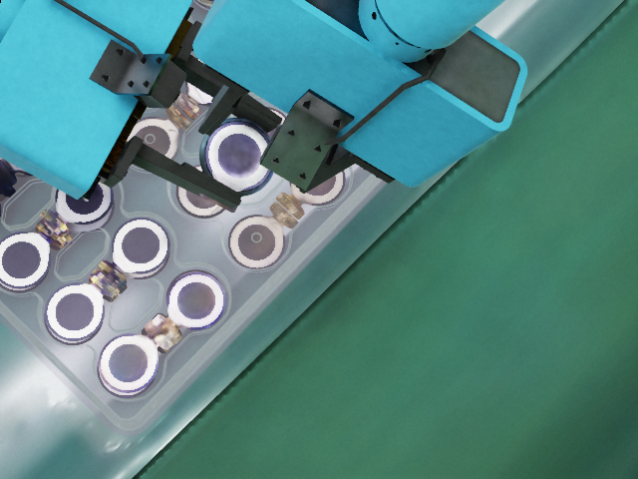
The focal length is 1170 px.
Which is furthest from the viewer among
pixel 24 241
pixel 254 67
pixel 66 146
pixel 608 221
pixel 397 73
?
pixel 608 221

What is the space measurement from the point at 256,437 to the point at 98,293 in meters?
0.159

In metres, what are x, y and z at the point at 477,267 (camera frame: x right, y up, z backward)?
(0.124, -0.022, -0.921)

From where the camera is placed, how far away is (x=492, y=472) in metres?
0.880

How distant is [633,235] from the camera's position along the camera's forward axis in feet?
3.061

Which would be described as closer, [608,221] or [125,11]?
[125,11]

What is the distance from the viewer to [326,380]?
0.893 metres

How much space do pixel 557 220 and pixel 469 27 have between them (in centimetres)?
44.8

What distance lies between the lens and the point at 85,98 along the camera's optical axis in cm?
67.6

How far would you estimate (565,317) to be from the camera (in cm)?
91.3

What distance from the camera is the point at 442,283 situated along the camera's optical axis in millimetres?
916

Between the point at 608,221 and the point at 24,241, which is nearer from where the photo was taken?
the point at 24,241

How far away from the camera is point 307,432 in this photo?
0.883m

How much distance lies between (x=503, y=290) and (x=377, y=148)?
346 millimetres

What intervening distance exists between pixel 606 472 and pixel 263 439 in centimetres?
25.9

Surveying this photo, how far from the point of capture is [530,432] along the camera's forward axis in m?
0.889

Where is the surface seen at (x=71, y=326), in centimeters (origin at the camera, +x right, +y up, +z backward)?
(-18.1, -6.4, -86.0)
